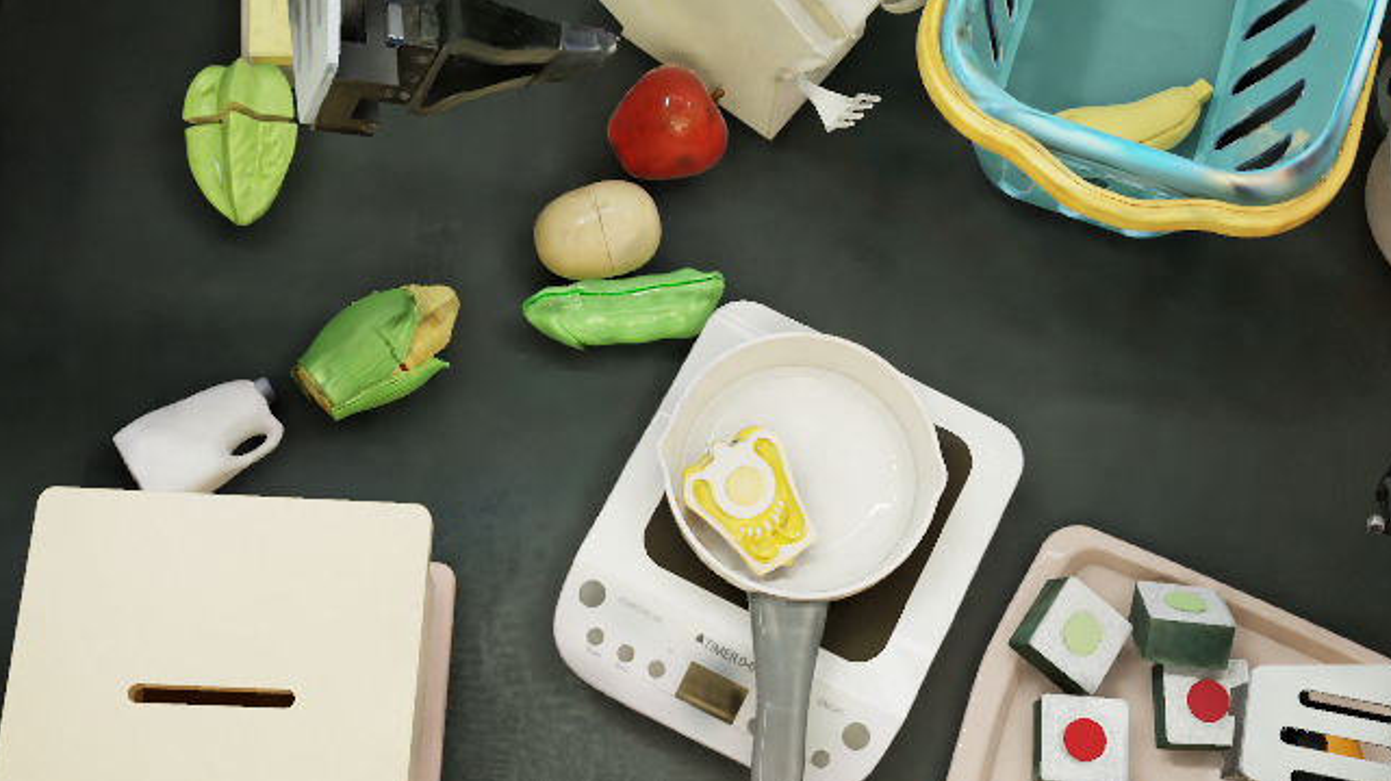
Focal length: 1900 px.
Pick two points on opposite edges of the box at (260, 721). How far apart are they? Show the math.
True span ≈ 18.1 cm
Edges: (4, 702), (442, 736)
Span in the image = sqrt((442 - 4)^2 + (736 - 702)^2) = 439 px
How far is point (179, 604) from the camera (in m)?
0.715
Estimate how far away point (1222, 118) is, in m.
0.927
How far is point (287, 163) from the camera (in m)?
0.871
